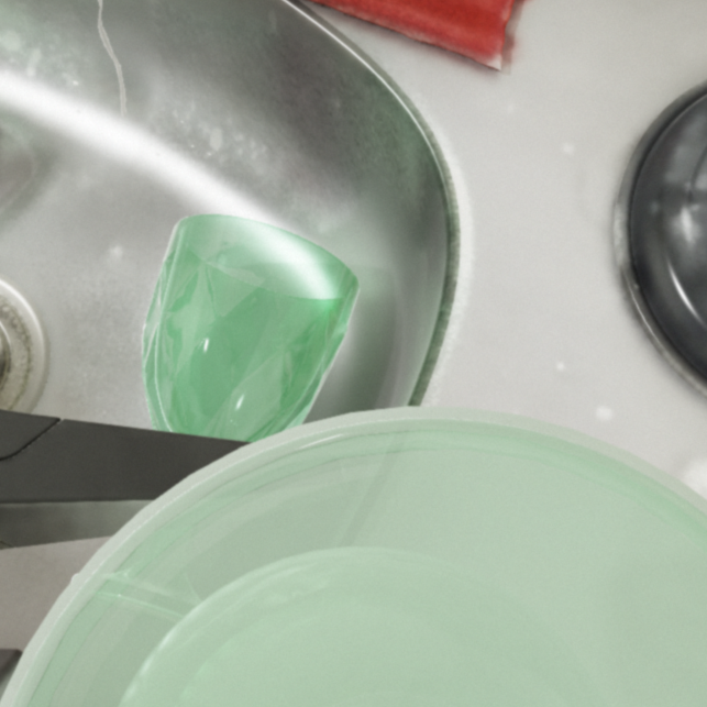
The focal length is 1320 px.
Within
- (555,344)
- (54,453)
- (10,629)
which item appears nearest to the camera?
(54,453)

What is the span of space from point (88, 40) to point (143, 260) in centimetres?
9.8

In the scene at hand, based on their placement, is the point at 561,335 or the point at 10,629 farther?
the point at 10,629

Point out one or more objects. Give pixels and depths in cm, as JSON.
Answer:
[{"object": "green goblet", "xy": [203, 350], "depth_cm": 49.8}]

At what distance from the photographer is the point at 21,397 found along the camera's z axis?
0.570m

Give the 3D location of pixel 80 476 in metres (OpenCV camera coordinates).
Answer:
(-0.034, 0.015, 0.163)

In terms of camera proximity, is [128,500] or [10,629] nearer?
[128,500]

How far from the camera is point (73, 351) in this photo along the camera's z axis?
575 mm

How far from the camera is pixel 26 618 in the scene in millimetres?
531

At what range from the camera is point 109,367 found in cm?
57.2

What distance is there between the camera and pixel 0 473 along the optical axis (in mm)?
161

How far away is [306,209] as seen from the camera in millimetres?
578

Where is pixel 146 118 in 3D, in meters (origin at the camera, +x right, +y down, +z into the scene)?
(-0.093, -0.105, 0.597)

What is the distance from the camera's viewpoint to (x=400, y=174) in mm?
500

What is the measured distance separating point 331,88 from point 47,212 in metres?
0.161

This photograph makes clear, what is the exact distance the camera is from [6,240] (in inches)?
23.26

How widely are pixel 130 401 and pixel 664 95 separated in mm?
253

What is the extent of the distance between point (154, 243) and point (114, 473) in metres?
0.434
